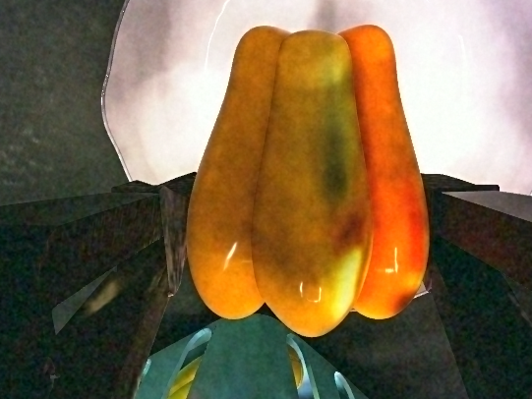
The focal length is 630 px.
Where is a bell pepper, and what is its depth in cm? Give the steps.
Pixel: (308, 203)
Edge pixels: (305, 29), (308, 336)
Apparent size = √((308 - 305)² + (336 - 29)²) = 307 px
True size ≈ 5.5 cm
Distance from the camera = focal length · true size / apparent size = 630 · 5.5 / 307 = 11.3 cm
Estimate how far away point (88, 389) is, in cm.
10.3
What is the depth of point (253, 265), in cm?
11.3
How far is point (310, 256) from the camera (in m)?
0.11
